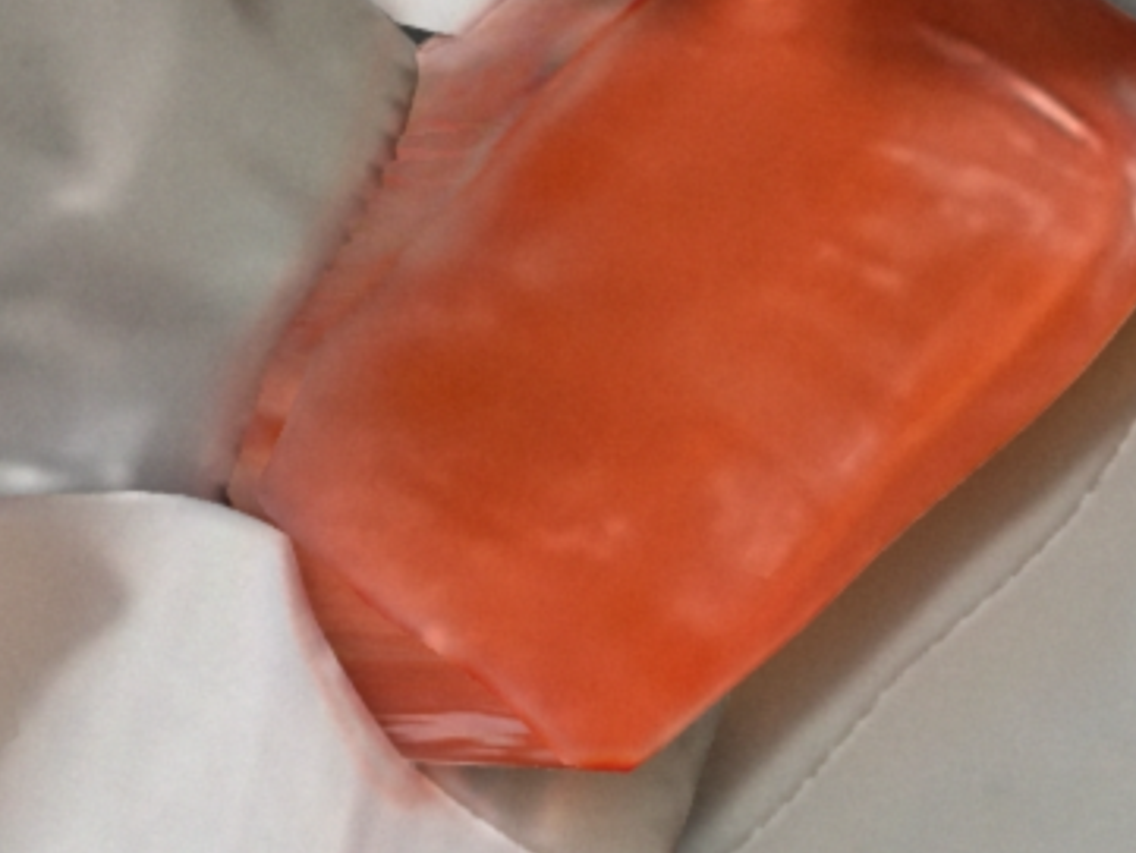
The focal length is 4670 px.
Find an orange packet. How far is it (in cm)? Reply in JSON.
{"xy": [722, 410], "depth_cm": 83.7}
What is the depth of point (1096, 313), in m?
0.859
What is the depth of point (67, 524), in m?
0.824
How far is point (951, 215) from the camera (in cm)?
84.7
